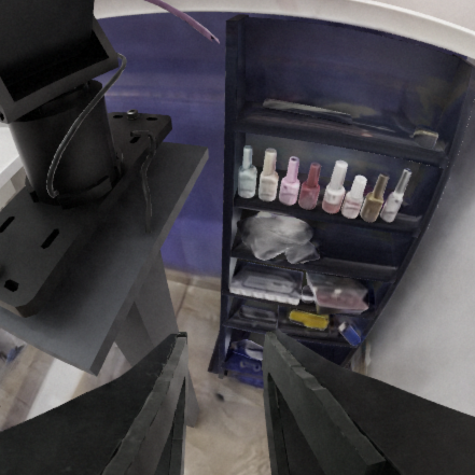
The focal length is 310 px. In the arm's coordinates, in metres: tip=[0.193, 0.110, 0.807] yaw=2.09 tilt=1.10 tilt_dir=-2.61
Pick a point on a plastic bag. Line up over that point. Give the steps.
Plastic bag: at (259, 231)
Where the gripper would land: (219, 458)
Error right in the image ≈ 0.067 m
Error up in the image ≈ 0.313 m
Image right, in the arm's axes = (cos(yaw), sin(yaw)) = (cos(2.09), sin(2.09)) = (-0.496, 0.868)
Image up, in the arm's axes = (-sin(yaw), cos(yaw)) = (-0.868, -0.496)
Move = error right * image right + error up * image up = 0.067 * (-0.496, 0.868) + 0.313 * (-0.868, -0.496) = (-0.305, -0.097) m
Goal = tip + move = (0.193, 0.110) + (-0.305, -0.097) = (-0.112, 0.013) m
Length of the move = sqrt((-0.305)^2 + (-0.097)^2) = 0.320 m
Lined up before moving (within 0.02 m)? 0.320 >= 0.02, so no
